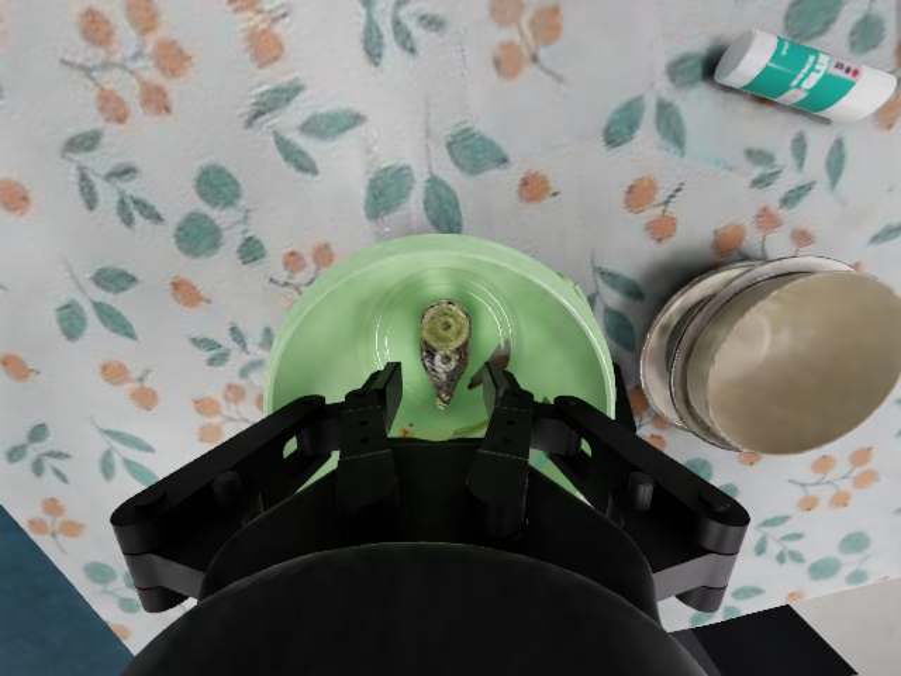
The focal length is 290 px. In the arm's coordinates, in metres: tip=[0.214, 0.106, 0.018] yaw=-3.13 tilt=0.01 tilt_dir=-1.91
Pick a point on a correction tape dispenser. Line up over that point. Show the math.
Correction tape dispenser: pixel (437, 342)
Going straight down, the gripper lands at: (443, 348)
Offset right in the picture ~ -0.005 m
Offset up in the picture ~ 0.005 m
Picture right, in the arm's axes = (cos(yaw), sin(yaw)) = (cos(-3.13), sin(-3.13)) = (-1.000, -0.012)
Picture up, in the arm's axes = (-sin(yaw), cos(yaw)) = (0.012, -1.000)
Move = offset right * picture right + offset up * picture up = -0.005 * (-1.000, -0.012) + 0.005 * (0.012, -1.000) = (0.005, -0.005) m
New position = tip + move = (0.214, 0.106) + (0.005, -0.005) = (0.219, 0.101) m
Length of the move = sqrt(0.005**2 + (-0.005)**2) = 0.007 m
Lined up before moving (within 0.02 m)? 0.007 < 0.02, so yes
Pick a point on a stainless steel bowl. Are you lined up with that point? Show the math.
Stainless steel bowl: pixel (677, 349)
Going straight down, the gripper lands at: (443, 348)
Offset right in the picture ~ 0.148 m
Offset up in the picture ~ 0.010 m
Picture right, in the arm's axes = (cos(yaw), sin(yaw)) = (cos(-3.13), sin(-3.13)) = (-1.000, -0.012)
Picture up, in the arm's axes = (-sin(yaw), cos(yaw)) = (0.012, -1.000)
Move = offset right * picture right + offset up * picture up = 0.148 * (-1.000, -0.012) + 0.010 * (0.012, -1.000) = (-0.148, -0.012) m
New position = tip + move = (0.214, 0.106) + (-0.148, -0.012) = (0.066, 0.094) m
Length of the move = sqrt((-0.148)**2 + (-0.012)**2) = 0.148 m
Lined up (within 0.02 m)? 0.148 >= 0.02, so no
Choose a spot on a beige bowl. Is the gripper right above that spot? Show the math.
Beige bowl: pixel (752, 376)
Going straight down, the gripper lands at: (443, 348)
Offset right in the picture ~ 0.238 m
Offset up in the picture ~ -0.021 m
Picture right, in the arm's axes = (cos(yaw), sin(yaw)) = (cos(-3.13), sin(-3.13)) = (-1.000, -0.012)
Picture up, in the arm's axes = (-sin(yaw), cos(yaw)) = (0.012, -1.000)
Move = offset right * picture right + offset up * picture up = 0.238 * (-1.000, -0.012) + (-0.021) * (0.012, -1.000) = (-0.238, 0.018) m
New position = tip + move = (0.214, 0.106) + (-0.238, 0.018) = (-0.024, 0.124) m
Length of the move = sqrt((-0.238)**2 + 0.018**2) = 0.239 m
Lined up (within 0.02 m)? 0.239 >= 0.02, so no
